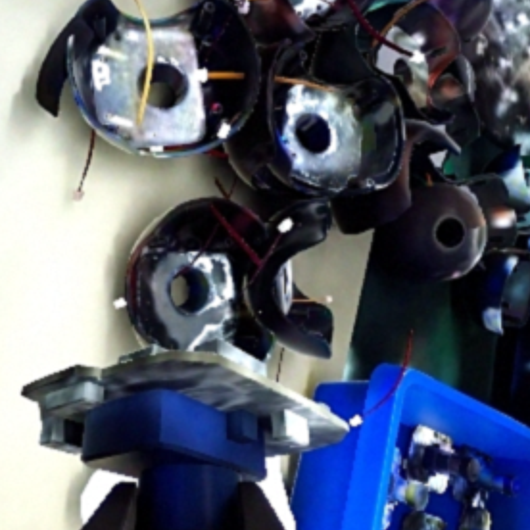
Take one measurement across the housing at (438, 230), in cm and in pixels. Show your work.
True size ≈ 8.1 cm
Edge pixels: (396, 280), (470, 194)
Apparent size = √((470 - 396)² + (280 - 194)²) = 113 px
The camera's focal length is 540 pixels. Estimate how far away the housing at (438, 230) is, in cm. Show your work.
Depth = focal length × true size / apparent size = 540 × 8.1 / 113 = 38.7 cm
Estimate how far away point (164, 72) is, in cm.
26.9
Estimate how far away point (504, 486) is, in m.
0.41
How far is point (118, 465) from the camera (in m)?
0.08
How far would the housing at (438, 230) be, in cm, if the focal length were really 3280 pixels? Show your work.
Depth = focal length × true size / apparent size = 3280 × 8.1 / 113 = 235.1 cm
